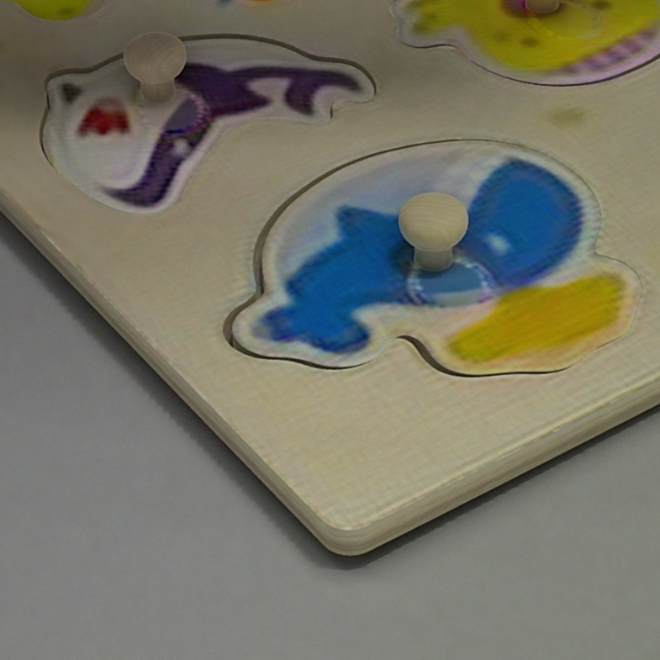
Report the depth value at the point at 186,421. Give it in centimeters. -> around 37.7 cm
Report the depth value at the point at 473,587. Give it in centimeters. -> around 34.5 cm
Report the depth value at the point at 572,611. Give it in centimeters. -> around 34.1 cm
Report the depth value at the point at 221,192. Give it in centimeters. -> around 40.9 cm
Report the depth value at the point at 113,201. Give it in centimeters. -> around 40.9 cm
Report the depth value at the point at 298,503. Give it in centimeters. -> around 35.0 cm
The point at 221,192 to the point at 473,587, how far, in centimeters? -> around 10.0 cm
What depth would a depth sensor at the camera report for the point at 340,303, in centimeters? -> around 38.5 cm
